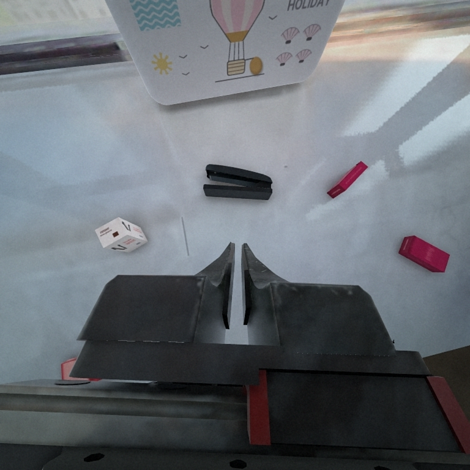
Is the gripper going to be short of the white box located at column 117, row 235 even after moving 9 cm in the direction it points? Reply YES or NO.
NO

does the gripper's pointing line pass within 4 cm of the black stapler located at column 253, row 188
Reply YES or NO.
NO

Sideways, where's the staple box located at column 436, row 263 compared to the fingertips (cm)? Tell me briefly.
My estimate is 34.3 cm to the right.

